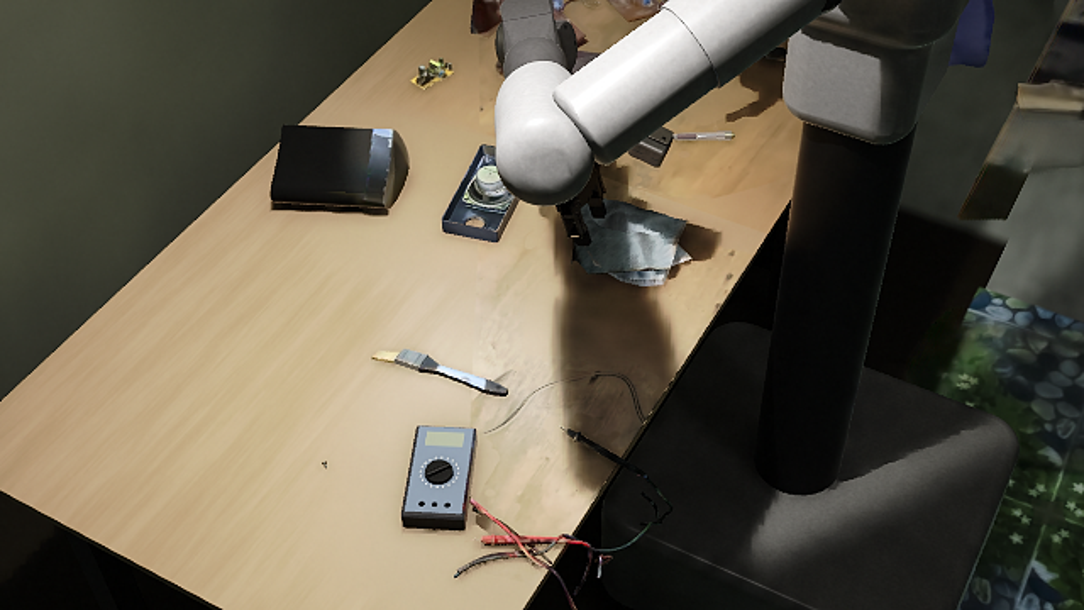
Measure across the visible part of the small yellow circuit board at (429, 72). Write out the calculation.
Real span ≈ 6.7 cm
Opposite edges: (411, 82), (451, 62)
Apparent span = √((451 - 411)² + (82 - 62)²) = 45 px
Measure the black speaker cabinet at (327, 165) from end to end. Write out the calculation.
Real span ≈ 17.4 cm
Opposite edges: (276, 163), (408, 169)
Apparent span = √((408 - 276)² + (169 - 163)²) = 132 px
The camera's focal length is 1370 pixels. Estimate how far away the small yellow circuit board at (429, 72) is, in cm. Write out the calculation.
Distance from the camera = focal length · real span / apparent span = 1370 · 6.7 / 45 = 204.0 cm
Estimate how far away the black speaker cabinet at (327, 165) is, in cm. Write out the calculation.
Distance from the camera = focal length · real span / apparent span = 1370 · 17.4 / 132 = 180.6 cm
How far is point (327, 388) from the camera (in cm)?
160.1
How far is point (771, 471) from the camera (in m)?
2.02
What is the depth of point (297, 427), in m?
1.56
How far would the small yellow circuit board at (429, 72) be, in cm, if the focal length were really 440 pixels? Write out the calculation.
Distance from the camera = focal length · real span / apparent span = 440 · 6.7 / 45 = 65.5 cm
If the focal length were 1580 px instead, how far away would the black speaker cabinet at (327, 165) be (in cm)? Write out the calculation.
Distance from the camera = focal length · real span / apparent span = 1580 · 17.4 / 132 = 208.3 cm
